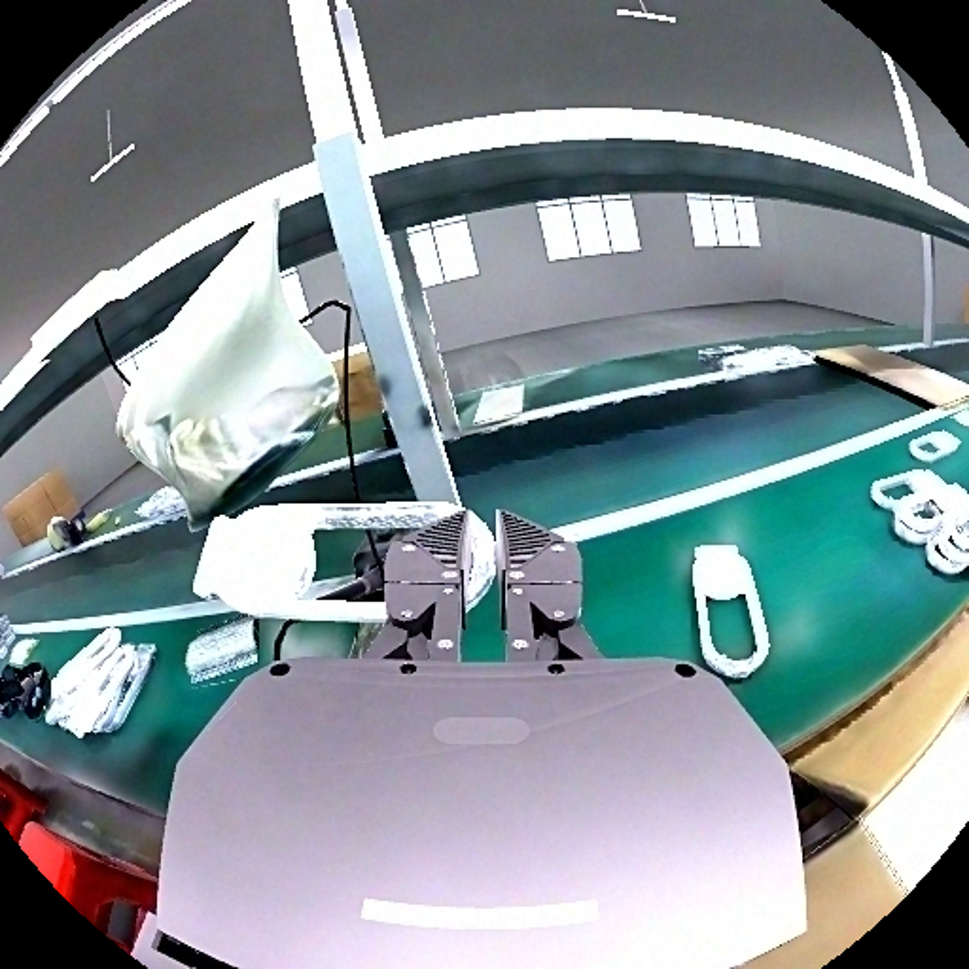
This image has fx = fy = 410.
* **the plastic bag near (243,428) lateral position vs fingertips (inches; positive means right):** -6.5
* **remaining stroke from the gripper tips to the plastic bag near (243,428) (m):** 0.058
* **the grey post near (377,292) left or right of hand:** left
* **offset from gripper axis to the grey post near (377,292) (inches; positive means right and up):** (-4.0, 6.6)
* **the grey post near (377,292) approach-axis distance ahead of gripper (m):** 0.193
